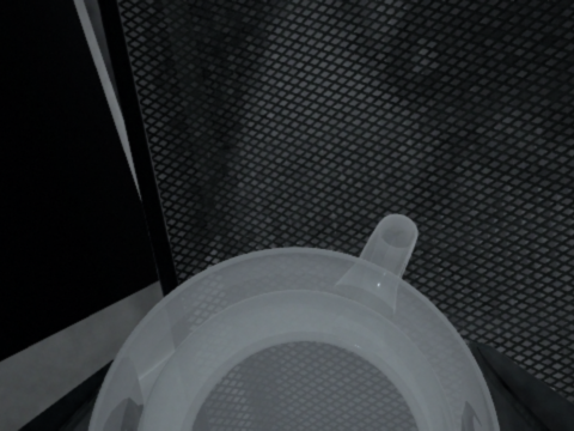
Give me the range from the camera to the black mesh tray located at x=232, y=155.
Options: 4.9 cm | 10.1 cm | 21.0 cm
21.0 cm
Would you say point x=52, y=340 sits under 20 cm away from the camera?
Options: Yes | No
Yes
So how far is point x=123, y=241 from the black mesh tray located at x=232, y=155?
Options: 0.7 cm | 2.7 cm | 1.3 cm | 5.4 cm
5.4 cm
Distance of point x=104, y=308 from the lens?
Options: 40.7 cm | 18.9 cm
18.9 cm
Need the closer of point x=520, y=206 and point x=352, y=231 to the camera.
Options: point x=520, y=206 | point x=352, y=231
point x=520, y=206
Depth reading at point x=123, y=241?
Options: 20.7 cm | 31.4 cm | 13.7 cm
20.7 cm
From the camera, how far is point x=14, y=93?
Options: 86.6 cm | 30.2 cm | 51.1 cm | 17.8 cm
17.8 cm
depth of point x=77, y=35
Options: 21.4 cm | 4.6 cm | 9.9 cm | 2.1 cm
21.4 cm
